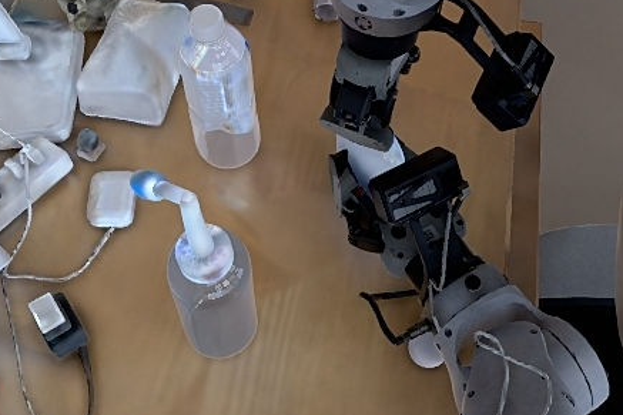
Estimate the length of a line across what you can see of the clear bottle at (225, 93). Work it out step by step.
Actual span ≈ 6.1 cm
Edge pixels: (188, 101), (253, 88)
Span in pixels = √((253 - 188)² + (101 - 88)²) = 66 px
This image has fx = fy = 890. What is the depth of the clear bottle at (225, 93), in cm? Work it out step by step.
Depth = focal length × actual span / span in pixels = 890 × 6.1 / 66 = 82.3 cm
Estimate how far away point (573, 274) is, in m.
1.265
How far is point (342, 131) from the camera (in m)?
0.704
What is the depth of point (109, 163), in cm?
90.5
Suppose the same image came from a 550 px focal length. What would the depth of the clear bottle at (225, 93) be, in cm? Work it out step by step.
Depth = focal length × actual span / span in pixels = 550 × 6.1 / 66 = 50.8 cm
